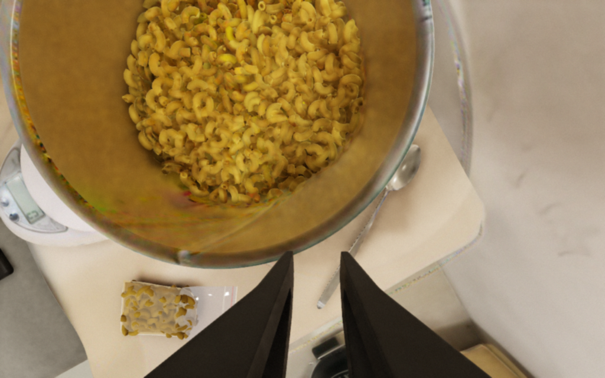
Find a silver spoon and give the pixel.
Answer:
[409, 172]

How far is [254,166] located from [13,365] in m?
0.40

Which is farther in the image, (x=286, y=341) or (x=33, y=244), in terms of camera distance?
(x=33, y=244)

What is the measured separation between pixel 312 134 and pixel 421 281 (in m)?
0.42

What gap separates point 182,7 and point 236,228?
16.7 centimetres

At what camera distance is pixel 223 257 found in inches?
5.33

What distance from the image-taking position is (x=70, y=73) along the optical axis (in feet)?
0.53

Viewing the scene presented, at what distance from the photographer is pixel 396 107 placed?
0.471ft

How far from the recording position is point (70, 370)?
1.707ft

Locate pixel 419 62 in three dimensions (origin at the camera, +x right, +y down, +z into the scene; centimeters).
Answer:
(5.5, -5.9, 12.8)

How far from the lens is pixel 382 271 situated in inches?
9.96

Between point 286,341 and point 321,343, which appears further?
point 321,343

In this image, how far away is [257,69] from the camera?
201 mm

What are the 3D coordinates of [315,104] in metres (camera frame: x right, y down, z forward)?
(0.009, -0.061, 0.196)

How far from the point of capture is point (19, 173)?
0.23 metres

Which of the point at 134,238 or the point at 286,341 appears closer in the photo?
the point at 286,341

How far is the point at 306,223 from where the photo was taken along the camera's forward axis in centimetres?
14.6

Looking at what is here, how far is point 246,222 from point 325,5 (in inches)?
5.96
